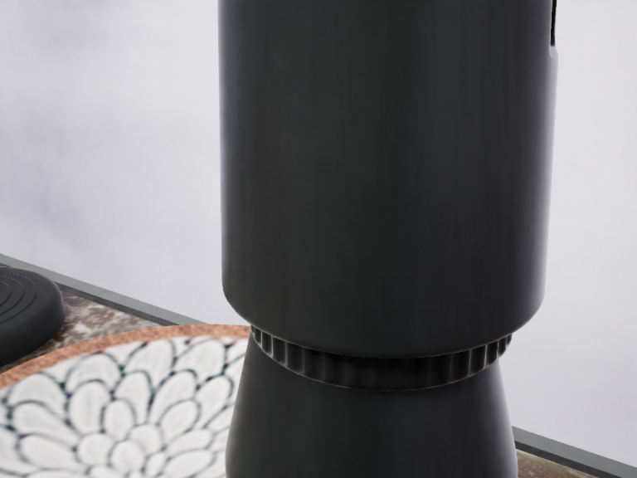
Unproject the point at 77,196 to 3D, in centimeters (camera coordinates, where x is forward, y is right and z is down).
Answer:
(49.3, -16.5, -2.9)

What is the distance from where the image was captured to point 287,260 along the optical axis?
4.4cm

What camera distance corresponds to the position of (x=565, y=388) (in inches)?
13.36

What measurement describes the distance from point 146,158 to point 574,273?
26.1cm

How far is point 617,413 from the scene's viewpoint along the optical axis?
1.080ft

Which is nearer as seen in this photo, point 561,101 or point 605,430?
point 561,101

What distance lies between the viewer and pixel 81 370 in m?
0.345

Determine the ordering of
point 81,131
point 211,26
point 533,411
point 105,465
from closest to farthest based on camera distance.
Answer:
point 105,465 < point 533,411 < point 211,26 < point 81,131

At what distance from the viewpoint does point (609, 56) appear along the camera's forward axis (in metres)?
0.284

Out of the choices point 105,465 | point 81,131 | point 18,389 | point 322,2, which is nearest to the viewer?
point 322,2

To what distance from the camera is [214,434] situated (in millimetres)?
318

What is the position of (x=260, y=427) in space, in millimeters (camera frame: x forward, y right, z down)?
(53, -4, 14)

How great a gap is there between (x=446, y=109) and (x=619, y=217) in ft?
0.943

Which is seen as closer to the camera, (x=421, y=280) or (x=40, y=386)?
(x=421, y=280)

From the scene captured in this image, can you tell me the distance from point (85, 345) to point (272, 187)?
1.107ft

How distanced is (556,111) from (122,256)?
0.997 ft

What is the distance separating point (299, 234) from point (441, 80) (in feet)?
0.040

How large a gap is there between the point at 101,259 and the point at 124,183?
0.067 meters

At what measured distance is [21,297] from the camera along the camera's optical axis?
415 mm

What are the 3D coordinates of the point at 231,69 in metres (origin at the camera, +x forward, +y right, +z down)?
(0.044, -0.005, -0.010)

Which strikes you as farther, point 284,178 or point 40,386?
point 40,386

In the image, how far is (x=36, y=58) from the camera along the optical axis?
1.546 ft

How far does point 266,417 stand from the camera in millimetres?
52
